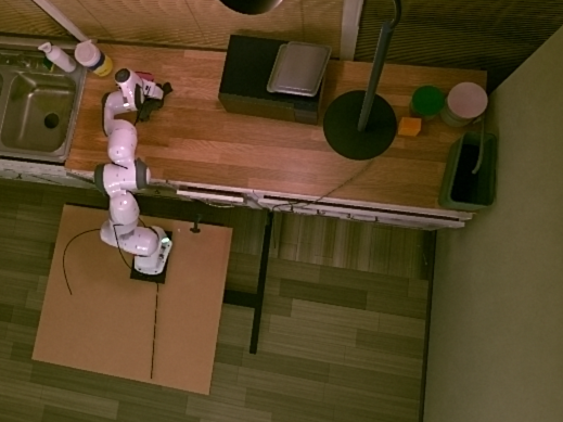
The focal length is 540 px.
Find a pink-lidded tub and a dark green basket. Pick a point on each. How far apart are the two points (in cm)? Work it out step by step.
Pink-lidded tub: pixel (463, 110), depth ≈ 214.1 cm
Dark green basket: pixel (473, 160), depth ≈ 227.0 cm
Gap in the image plane ≈ 22.5 cm
Depth gap = 227.0 - 214.1 = 12.9 cm
Total distance = sqrt(gap in the image plane^2 + depth gap^2) = sqrt(22.5^2 + 12.9^2) = 25.9 cm
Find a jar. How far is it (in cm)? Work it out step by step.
Position in the image: (430, 99)
Edge pixels: (412, 97), (441, 109)
Span in pixels = sqrt((441 - 412)^2 + (109 - 97)^2) = 31 px
Physical span ≈ 12.5 cm
Depth = focal length * physical span / span in pixels = 540 * 12.5 / 31 = 217.7 cm
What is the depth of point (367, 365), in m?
3.02
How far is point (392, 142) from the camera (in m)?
2.35
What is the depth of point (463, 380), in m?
2.19
